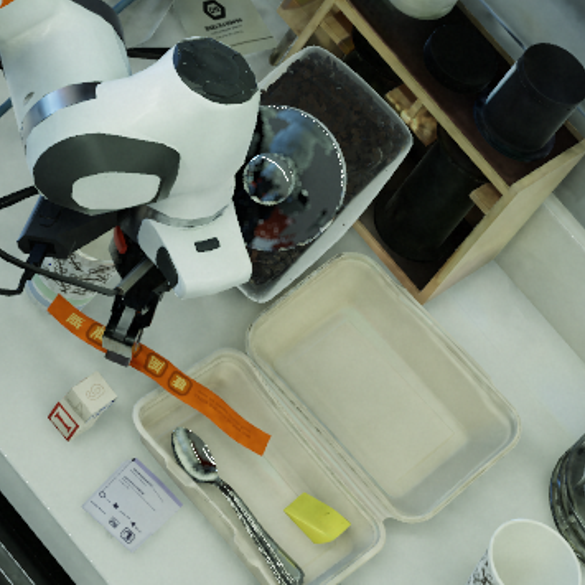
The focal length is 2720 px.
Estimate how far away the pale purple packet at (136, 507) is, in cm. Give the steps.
Physical span ≈ 6.2 cm
Edges: (106, 479), (158, 528)
Span in the image = √((158 - 106)² + (528 - 479)²) = 71 px
Distance = focal length · physical span / span in the image = 2720 · 6.2 / 71 = 237.5 cm
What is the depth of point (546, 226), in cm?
261.1
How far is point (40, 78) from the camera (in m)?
2.062
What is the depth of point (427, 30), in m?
2.535
